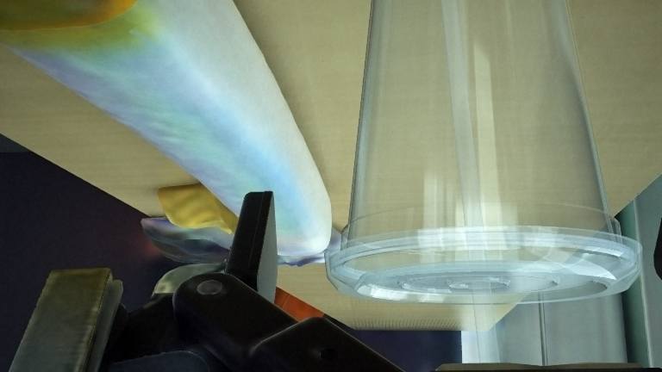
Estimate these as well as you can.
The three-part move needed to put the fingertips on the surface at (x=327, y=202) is 4 centimeters to the left, 17 centimeters down and 35 centimeters forward.
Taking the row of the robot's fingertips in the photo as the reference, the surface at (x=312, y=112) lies above it.
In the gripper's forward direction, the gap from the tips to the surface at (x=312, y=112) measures 25 centimeters.
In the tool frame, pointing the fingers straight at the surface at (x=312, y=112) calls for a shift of 4 centimeters to the left and 6 centimeters down.
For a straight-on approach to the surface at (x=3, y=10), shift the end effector 11 centimeters to the left and 4 centimeters up.
